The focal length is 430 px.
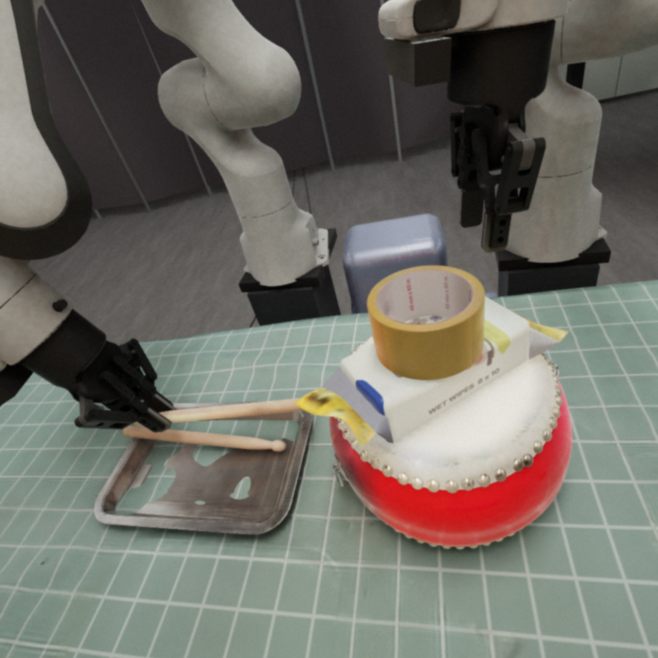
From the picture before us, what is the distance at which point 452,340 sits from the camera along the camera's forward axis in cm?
32.7

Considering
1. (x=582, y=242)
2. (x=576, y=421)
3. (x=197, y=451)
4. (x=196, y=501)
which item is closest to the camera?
(x=576, y=421)

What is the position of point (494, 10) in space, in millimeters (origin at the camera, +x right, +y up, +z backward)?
(108, 208, -282)

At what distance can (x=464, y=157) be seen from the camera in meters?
0.391

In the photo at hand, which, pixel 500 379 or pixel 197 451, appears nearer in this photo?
pixel 500 379

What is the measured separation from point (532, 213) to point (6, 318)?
716 millimetres

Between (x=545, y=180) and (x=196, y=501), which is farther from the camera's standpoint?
(x=545, y=180)

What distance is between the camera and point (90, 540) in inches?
20.01

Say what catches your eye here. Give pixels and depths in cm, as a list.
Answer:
- drumstick (213, 437): 56.6 cm
- yellow tape roll (454, 354): 33.5 cm
- silver metal tray (240, 518): 49.0 cm

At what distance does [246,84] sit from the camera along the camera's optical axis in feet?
2.049

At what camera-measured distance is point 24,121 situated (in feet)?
1.106

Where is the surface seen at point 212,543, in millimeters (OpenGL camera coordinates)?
(-130, -239, -475)

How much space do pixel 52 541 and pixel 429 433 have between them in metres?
0.480

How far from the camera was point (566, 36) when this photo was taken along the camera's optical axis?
537 mm

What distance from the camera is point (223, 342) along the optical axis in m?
0.757

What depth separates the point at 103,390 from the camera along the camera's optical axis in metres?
0.478

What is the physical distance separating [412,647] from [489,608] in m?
0.075

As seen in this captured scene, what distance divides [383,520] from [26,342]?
0.387m
